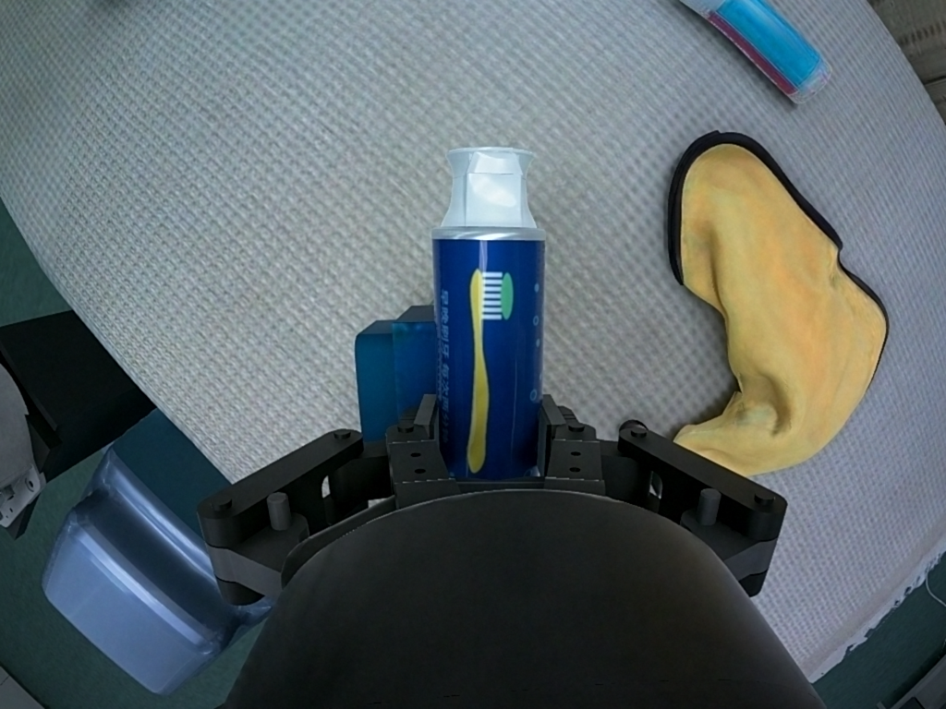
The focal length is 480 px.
(1) Report fingertip-to-yellow cloth at (758, 260) range.
Options: 399 mm | 241 mm
Solution: 241 mm
